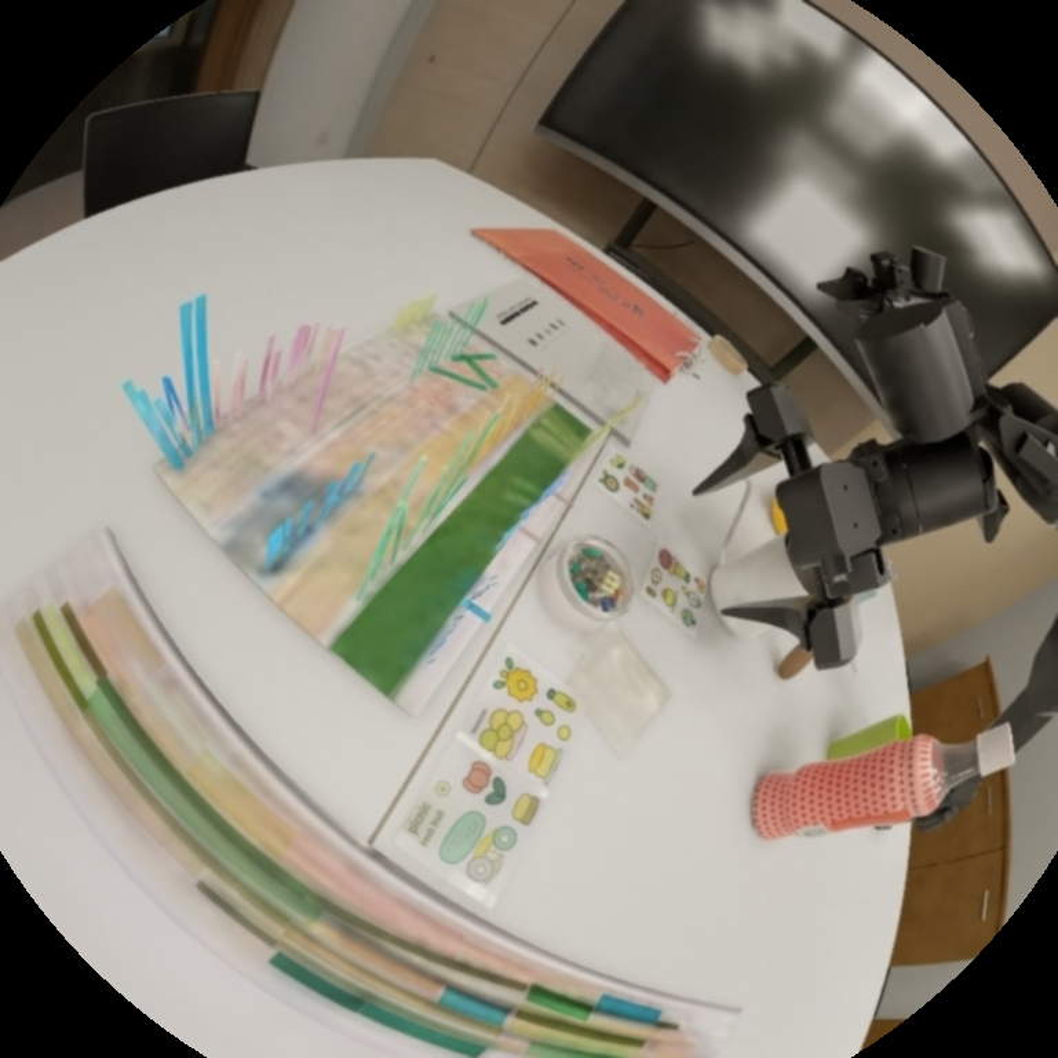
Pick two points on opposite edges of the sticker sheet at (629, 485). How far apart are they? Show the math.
Actual span ≈ 6.7 cm
Edge pixels: (603, 464), (656, 506)
Span in the image = sqrt((656 - 603)^2 + (506 - 464)^2) = 68 px
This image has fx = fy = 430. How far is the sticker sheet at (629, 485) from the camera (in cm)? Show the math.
Distance from the camera = focal length * actual span / span in the image = 430 * 6.7 / 68 = 42.4 cm
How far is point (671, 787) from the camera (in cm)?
25.7
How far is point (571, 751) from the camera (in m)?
0.241
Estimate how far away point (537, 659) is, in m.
0.264
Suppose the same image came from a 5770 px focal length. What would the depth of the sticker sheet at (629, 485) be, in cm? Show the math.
Distance from the camera = focal length * actual span / span in the image = 5770 * 6.7 / 68 = 568.5 cm
